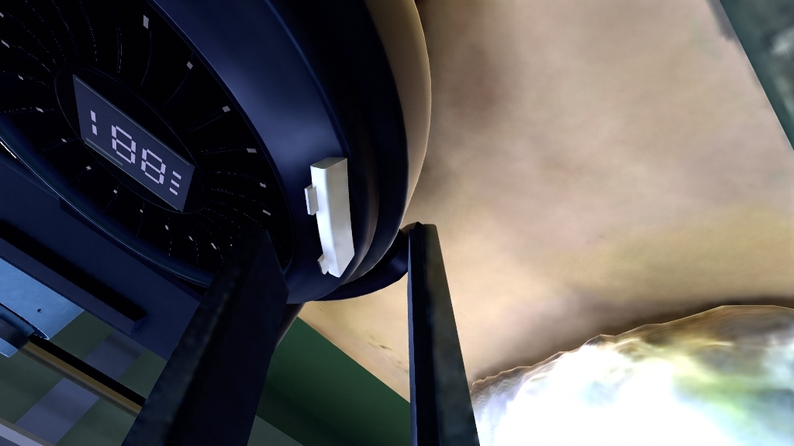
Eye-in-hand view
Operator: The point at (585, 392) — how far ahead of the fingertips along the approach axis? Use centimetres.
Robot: 0.6 cm
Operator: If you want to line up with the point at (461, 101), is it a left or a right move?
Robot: Right
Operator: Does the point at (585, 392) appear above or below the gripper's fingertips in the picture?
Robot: Below
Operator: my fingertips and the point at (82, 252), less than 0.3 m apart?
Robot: Yep
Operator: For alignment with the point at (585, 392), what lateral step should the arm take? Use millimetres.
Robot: 116 mm right
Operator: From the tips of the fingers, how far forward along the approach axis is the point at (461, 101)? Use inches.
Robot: 3.5 in
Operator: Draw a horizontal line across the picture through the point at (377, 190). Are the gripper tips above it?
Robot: Nope
